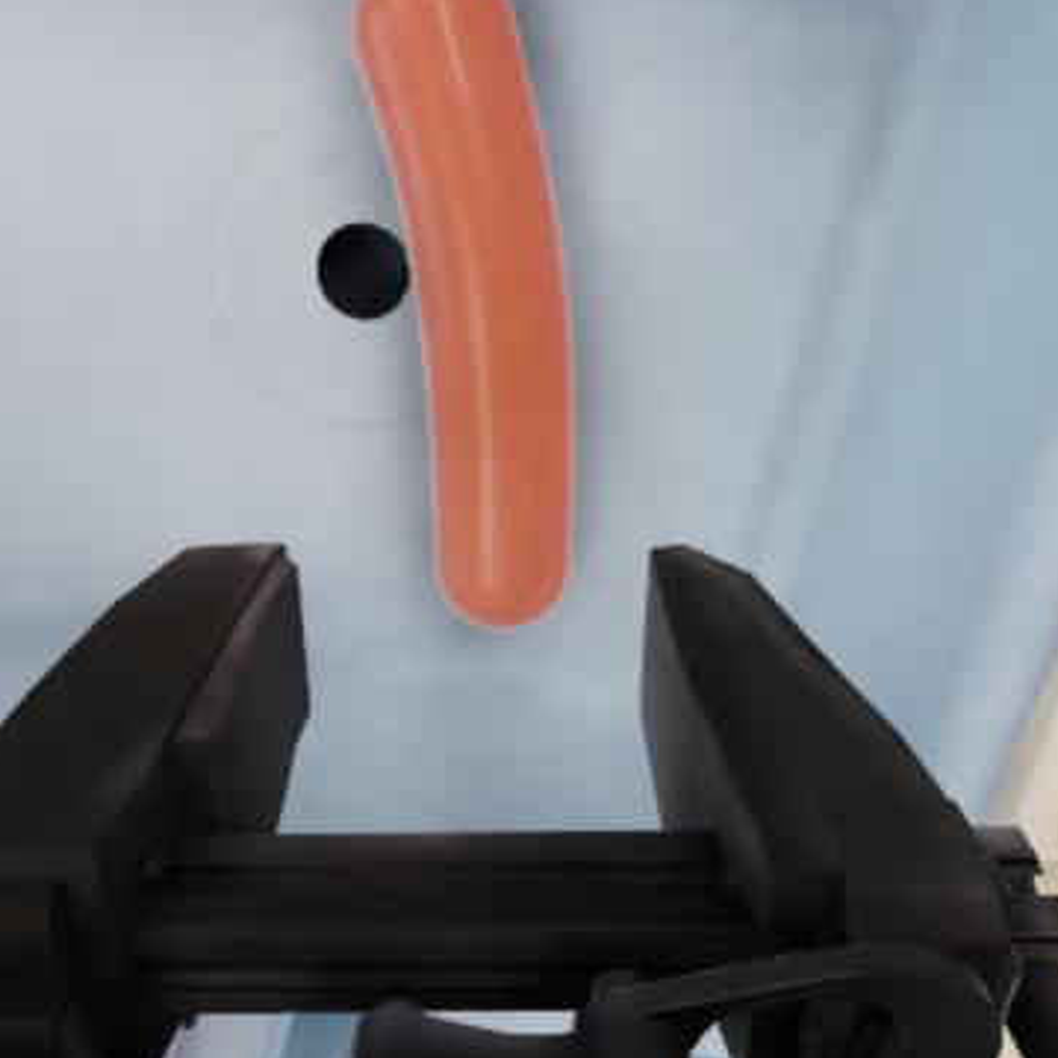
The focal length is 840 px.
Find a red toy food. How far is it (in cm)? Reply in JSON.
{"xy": [458, 160], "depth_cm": 12.8}
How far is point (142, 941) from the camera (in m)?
0.07
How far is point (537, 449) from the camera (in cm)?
14.3
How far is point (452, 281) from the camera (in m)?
0.13
